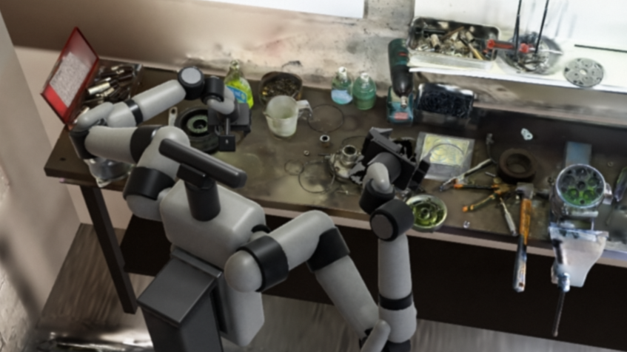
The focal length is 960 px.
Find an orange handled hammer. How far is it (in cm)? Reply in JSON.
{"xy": [519, 277], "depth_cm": 231.2}
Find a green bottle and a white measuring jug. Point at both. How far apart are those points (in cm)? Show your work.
Green bottle: at (344, 95), depth ≈ 264.2 cm
White measuring jug: at (286, 120), depth ≈ 252.7 cm
Offset in the image plane ≈ 17.6 cm
Depth offset = 264.2 - 252.7 = 11.5 cm
Straight-line distance = √(offset in the image plane² + depth offset²) = √(17.6² + 11.5²) = 21.0 cm
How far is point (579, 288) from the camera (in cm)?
302.9
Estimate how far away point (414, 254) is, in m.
3.117
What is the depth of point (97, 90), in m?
2.674
